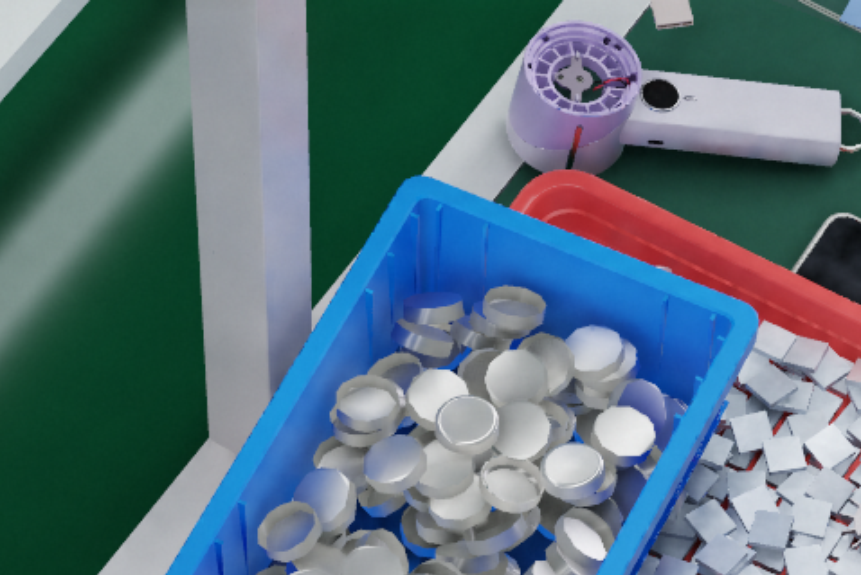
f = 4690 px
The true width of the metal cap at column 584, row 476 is 0.1 ft.
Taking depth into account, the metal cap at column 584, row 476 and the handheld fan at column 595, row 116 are 0.9 ft apart.
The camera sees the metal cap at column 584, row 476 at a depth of 7.6 ft.
